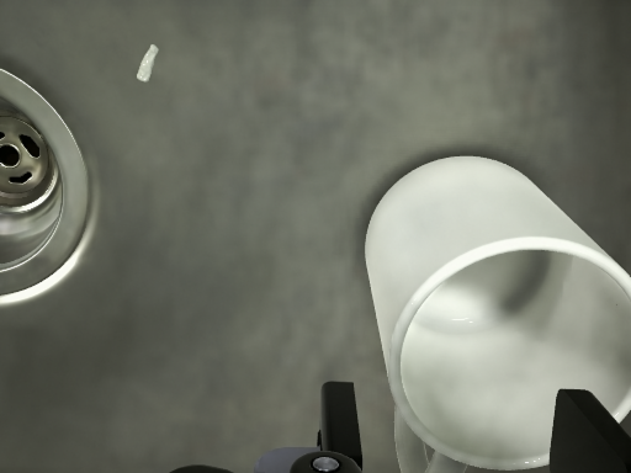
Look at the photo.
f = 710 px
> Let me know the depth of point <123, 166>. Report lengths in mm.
Roughly 312 millimeters
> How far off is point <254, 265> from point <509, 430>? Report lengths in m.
Roughly 0.135 meters
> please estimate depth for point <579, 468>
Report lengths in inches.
Roughly 5.7 inches
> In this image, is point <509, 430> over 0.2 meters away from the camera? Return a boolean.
True
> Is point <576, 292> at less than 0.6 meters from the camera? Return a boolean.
True
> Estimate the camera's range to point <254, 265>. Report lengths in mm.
Roughly 328 millimeters
